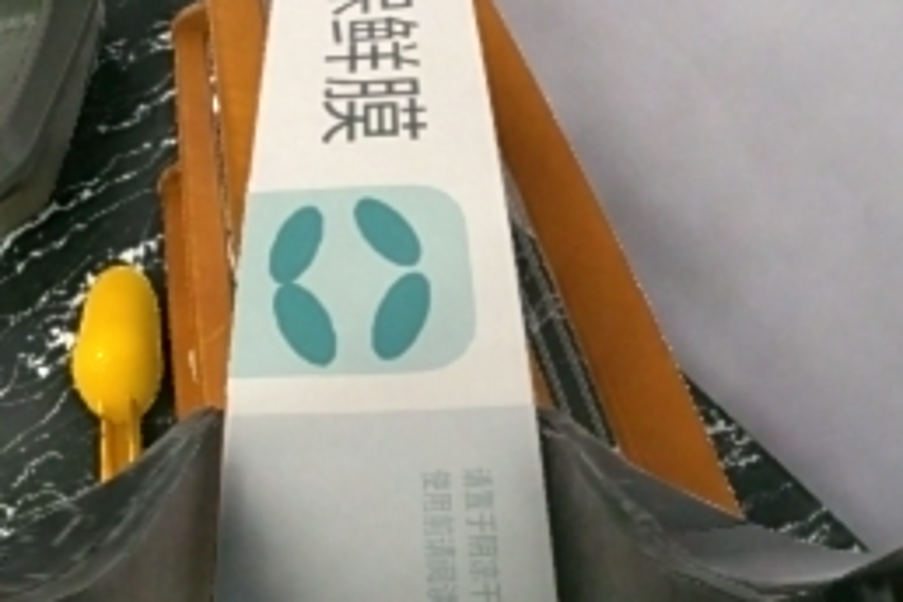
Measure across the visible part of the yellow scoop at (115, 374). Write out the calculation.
Physical size ~ 5.6 cm
Opposite edges: (74, 374), (160, 374)
Size in the image = 160 - 74 = 86 px
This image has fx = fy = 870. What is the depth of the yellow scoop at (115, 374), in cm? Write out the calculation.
Distance = focal length * physical size / size in the image = 870 * 5.6 / 86 = 56.7 cm
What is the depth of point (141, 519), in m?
0.092
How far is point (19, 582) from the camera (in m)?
0.067
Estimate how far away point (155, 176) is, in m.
0.685
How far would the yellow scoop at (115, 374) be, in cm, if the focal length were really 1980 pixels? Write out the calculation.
Distance = focal length * physical size / size in the image = 1980 * 5.6 / 86 = 128.9 cm
